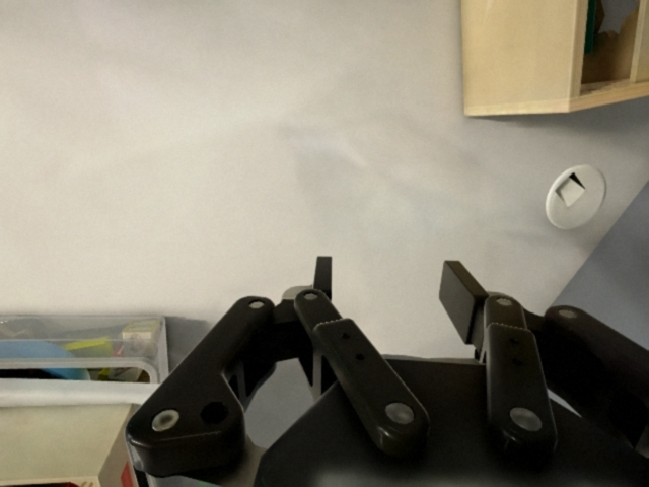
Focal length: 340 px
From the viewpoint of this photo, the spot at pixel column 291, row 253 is 402 mm away.
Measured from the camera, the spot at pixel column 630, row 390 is 91 mm away.
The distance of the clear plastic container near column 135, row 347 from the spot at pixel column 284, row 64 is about 310 mm.
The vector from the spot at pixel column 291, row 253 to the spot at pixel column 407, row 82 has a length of 226 mm.
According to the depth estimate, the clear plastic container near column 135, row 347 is 322 mm from the camera.
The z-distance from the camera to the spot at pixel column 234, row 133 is 348 mm.
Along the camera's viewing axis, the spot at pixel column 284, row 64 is 334 mm out.
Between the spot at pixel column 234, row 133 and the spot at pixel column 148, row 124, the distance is 83 mm.
